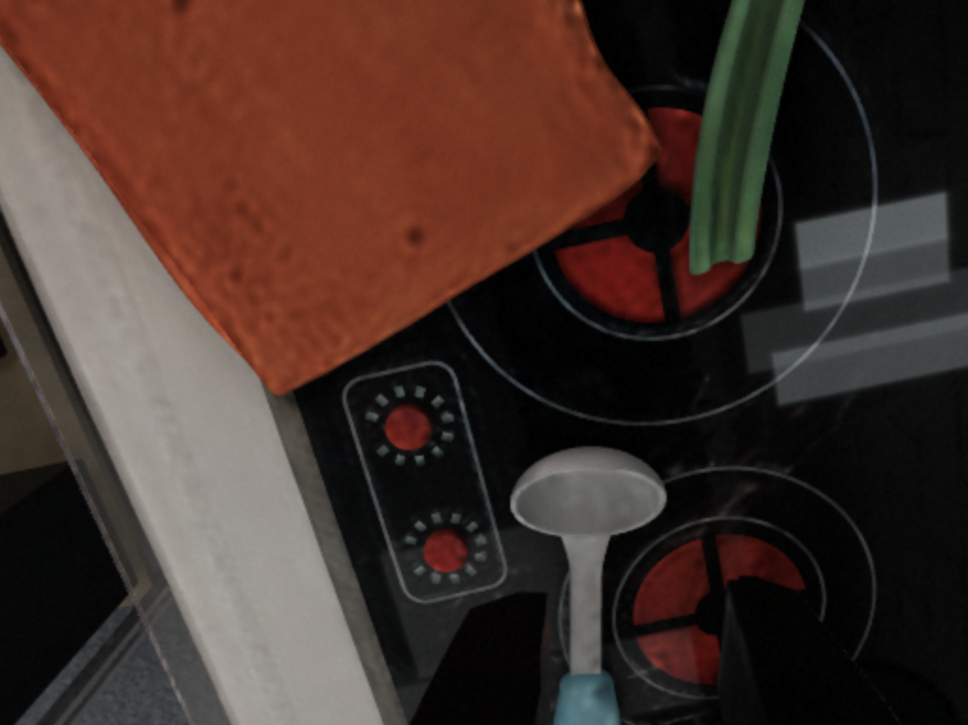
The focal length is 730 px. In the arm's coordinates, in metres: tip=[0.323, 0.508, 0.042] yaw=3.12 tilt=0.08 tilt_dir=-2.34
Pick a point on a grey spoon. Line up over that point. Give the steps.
Grey spoon: at (562, 505)
Spot straight below the gripper: (601, 473)
Offset right in the image ≈ -0.011 m
Offset up in the image ≈ -0.009 m
Image right, in the arm's axes = (cos(yaw), sin(yaw)) = (cos(3.12), sin(3.12)) = (-1.000, 0.022)
Image up, in the arm's axes = (-sin(yaw), cos(yaw)) = (-0.022, -1.000)
Move = offset right * image right + offset up * image up = -0.011 * (-1.000, 0.022) + (-0.009) * (-0.022, -1.000) = (0.011, 0.009) m
Goal = tip + move = (0.323, 0.508) + (0.011, 0.009) = (0.334, 0.517) m
Distance to move = sqrt(0.011^2 + 0.009^2) = 0.014 m
Lined up before the move (within 0.02 m)? 0.014 < 0.02, so yes
